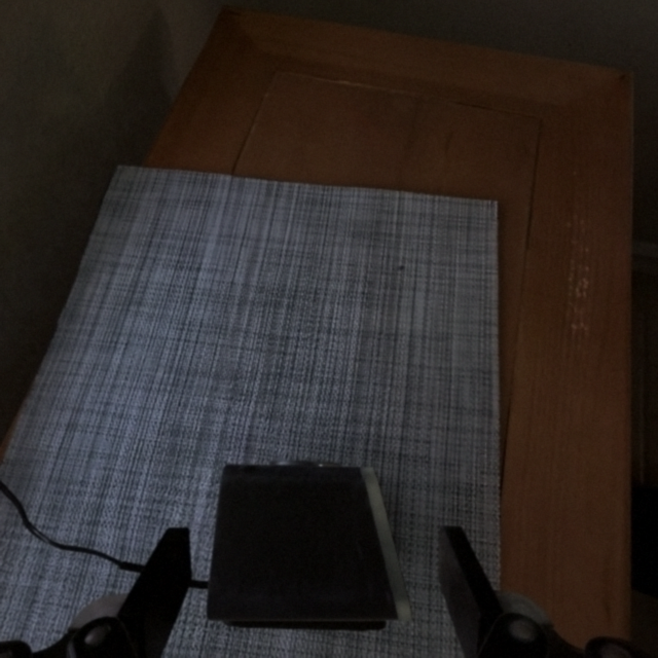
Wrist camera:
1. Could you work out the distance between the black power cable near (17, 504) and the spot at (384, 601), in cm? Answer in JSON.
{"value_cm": 21}
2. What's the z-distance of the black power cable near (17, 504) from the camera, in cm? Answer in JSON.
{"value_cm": 24}
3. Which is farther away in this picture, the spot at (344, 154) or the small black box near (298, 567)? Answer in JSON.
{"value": "spot at (344, 154)"}
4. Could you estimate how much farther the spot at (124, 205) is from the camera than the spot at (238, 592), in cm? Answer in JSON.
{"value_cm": 18}
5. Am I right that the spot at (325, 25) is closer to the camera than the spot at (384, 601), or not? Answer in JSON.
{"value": false}
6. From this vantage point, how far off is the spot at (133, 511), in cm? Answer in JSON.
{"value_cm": 27}
